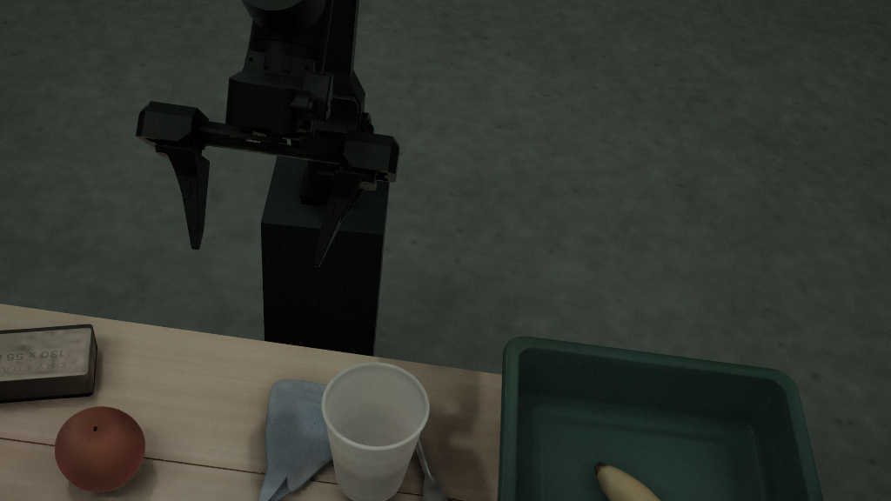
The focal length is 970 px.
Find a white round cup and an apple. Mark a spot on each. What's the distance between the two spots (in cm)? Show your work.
White round cup: at (365, 410), depth ≈ 86.7 cm
Apple: at (110, 452), depth ≈ 80.0 cm
Gap in the image plane ≈ 20.6 cm
Depth gap = 86.7 - 80.0 = 6.7 cm
Distance = sqrt(gap in the image plane^2 + depth gap^2) = sqrt(20.6^2 + 6.7^2) = 21.7 cm
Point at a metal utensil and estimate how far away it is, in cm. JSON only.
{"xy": [435, 490], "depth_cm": 87.2}
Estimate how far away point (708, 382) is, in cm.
93.2
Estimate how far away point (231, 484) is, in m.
0.860
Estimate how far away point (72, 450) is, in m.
0.796
